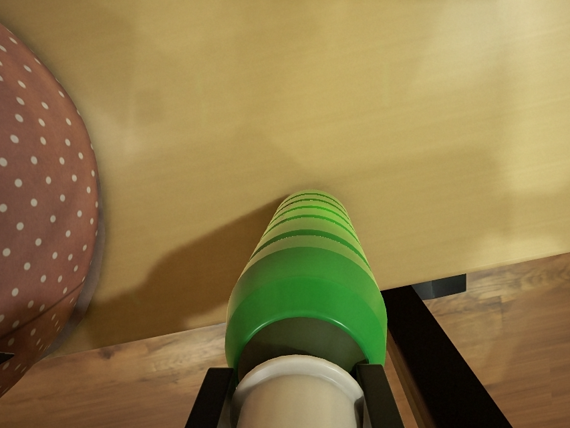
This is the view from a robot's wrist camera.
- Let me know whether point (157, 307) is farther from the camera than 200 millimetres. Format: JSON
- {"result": true}
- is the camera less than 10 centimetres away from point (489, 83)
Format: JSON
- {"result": false}
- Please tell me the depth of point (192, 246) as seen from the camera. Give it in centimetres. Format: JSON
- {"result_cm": 29.3}
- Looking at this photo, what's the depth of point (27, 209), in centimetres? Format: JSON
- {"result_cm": 21.1}
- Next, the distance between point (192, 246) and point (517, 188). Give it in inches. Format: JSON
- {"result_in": 11.2}
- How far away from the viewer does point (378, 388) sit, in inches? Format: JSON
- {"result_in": 3.2}
